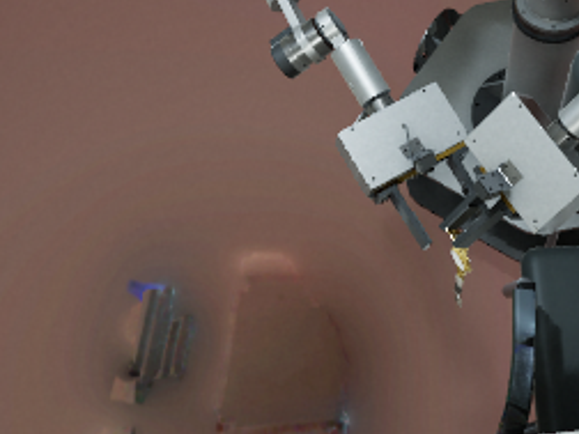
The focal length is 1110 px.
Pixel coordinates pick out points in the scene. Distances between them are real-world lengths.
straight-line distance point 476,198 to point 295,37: 32 centimeters
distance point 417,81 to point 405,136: 110 centimeters
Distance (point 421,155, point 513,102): 13 centimeters
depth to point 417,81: 246 centimeters
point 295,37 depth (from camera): 143 centimeters
